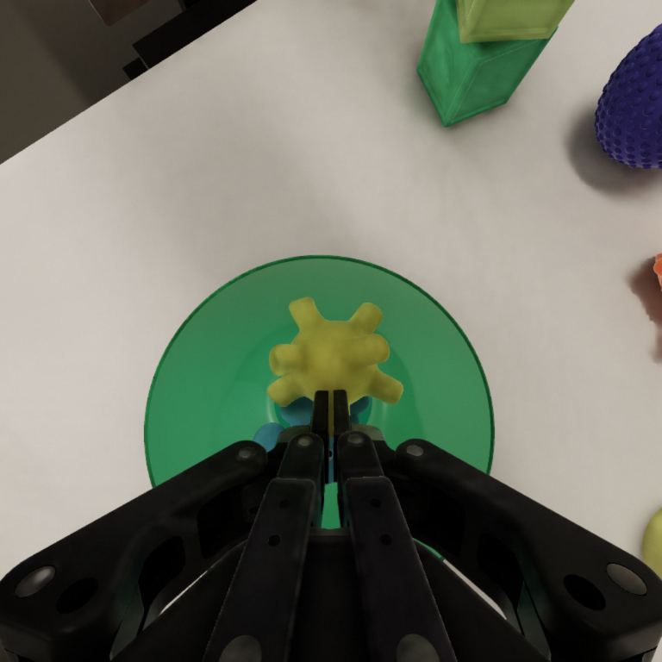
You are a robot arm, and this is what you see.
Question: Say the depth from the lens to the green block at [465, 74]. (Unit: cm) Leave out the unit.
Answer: 18.7

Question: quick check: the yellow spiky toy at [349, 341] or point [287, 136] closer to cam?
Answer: yellow spiky toy at [349, 341]

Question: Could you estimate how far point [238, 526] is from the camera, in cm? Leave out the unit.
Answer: 9.2

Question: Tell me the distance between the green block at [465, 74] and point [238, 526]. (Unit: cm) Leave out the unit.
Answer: 27.0

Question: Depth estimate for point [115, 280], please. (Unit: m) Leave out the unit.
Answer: 0.217

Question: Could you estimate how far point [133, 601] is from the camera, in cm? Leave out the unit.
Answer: 6.1

